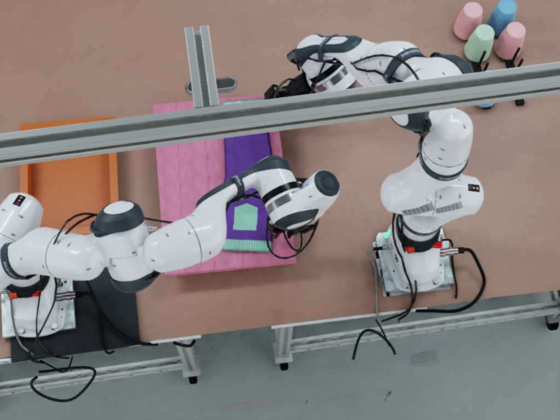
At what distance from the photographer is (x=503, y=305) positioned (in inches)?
128.97

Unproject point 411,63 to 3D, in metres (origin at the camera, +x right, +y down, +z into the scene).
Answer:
(0.295, -0.329, 2.001)

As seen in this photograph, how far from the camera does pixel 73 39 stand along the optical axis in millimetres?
2779

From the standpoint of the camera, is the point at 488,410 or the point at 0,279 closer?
the point at 0,279

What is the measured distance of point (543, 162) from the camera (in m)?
2.67

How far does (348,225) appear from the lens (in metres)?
2.58

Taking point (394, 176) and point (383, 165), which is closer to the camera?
point (394, 176)

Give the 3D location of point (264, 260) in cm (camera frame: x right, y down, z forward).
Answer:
(-4.1, 13.9, 244.7)

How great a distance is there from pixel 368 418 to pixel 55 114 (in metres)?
1.48

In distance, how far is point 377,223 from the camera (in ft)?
8.46

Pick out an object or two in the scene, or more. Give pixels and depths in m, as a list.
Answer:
- pink cup (474, 17): 2.708 m
- green cup (477, 41): 2.693 m

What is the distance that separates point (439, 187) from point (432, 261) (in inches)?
14.98

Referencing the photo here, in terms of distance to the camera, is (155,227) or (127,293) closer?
(155,227)

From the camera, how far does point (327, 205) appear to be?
215.0 cm

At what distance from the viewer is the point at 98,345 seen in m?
2.42

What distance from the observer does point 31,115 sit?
2677 millimetres

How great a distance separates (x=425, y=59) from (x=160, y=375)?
5.375 feet

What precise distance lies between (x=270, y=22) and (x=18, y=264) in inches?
47.07
